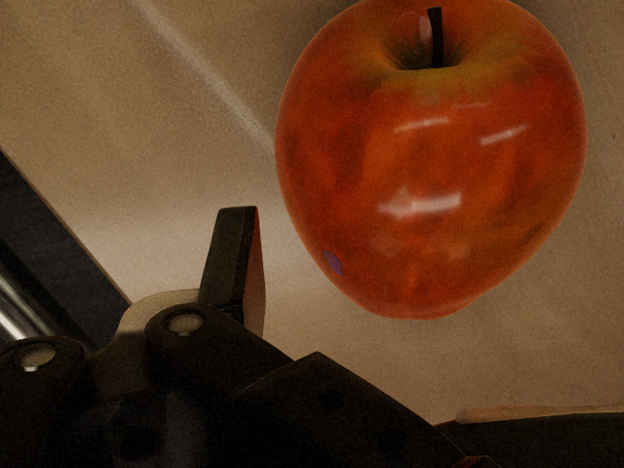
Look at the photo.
Input: Say the depth of the apple seen at <377, 107>. Reply in plain English.
Output: Close to 16.2 cm.
Input: please estimate depth for the spot at pixel <577, 51>
Reply in plain English.
Output: That's 22.7 cm.
Input: Calculate the distance from the spot at pixel <509, 138> to the apple seen at <377, 107>. Reply in plain English.
Output: About 2.8 cm.
